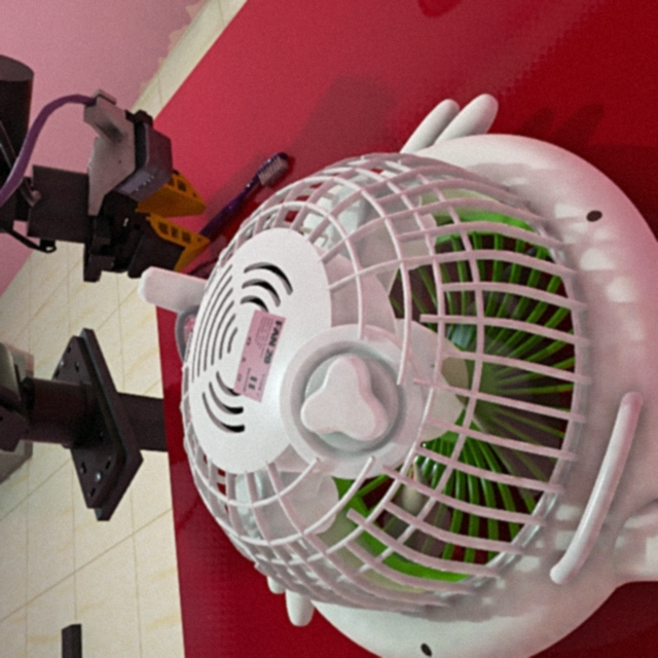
The z-distance from the camera to the spot at (304,450) is 24.6 centimeters.
Of the white animal shaped fan @ (308,377) and the purple toothbrush @ (230,208), the more remote from the camera is the purple toothbrush.
Straight-line distance, the spot at (304,450) to the white animal shaped fan @ (308,377): 2.6 centimeters.
Looking at the spot at (626,513) and the spot at (266,43), what sits nearer the lens is the spot at (626,513).
Of the spot at (391,197) and the spot at (194,562), the camera is closer to the spot at (391,197).
